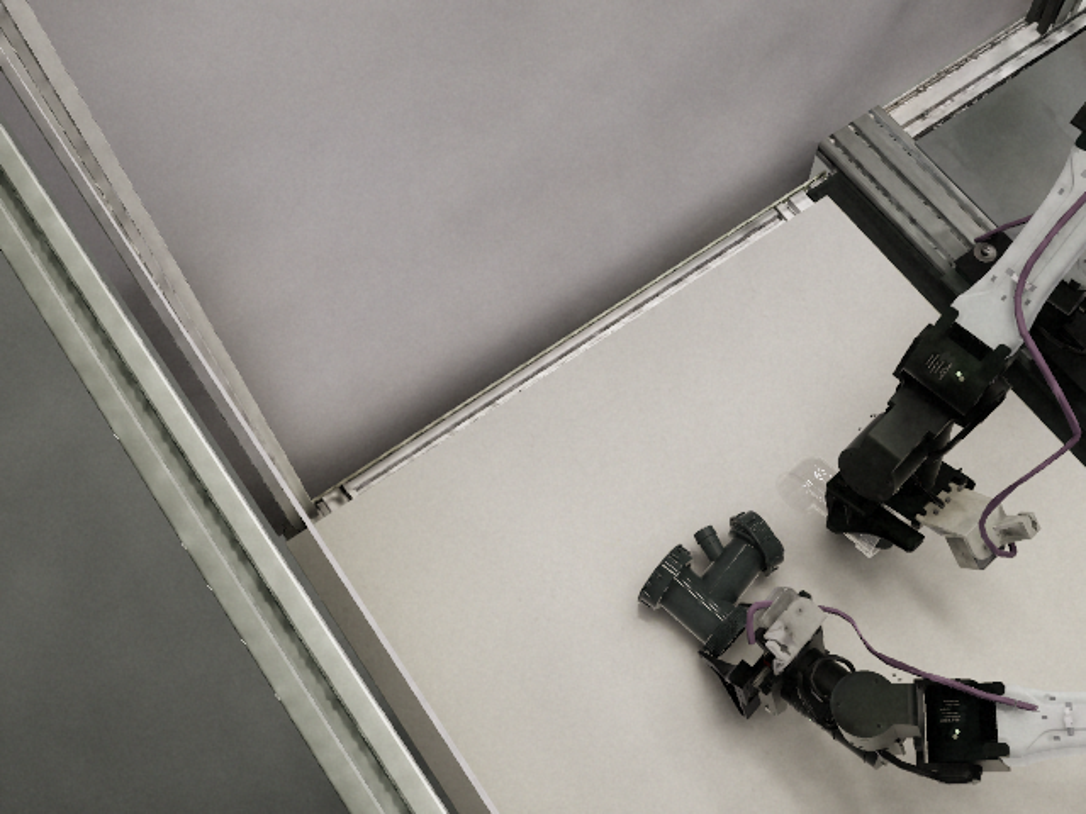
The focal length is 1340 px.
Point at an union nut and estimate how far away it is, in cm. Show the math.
Pixel: (757, 528)
Endpoints: (740, 512), (776, 568)
Size in pixels = sqrt((776 - 740)^2 + (568 - 512)^2) = 67 px
Real size ≈ 6.6 cm
Distance = focal length * real size / size in pixels = 1340 * 6.6 / 67 = 132.0 cm
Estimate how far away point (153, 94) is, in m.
0.858
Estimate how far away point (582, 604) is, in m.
1.356
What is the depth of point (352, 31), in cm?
92.5
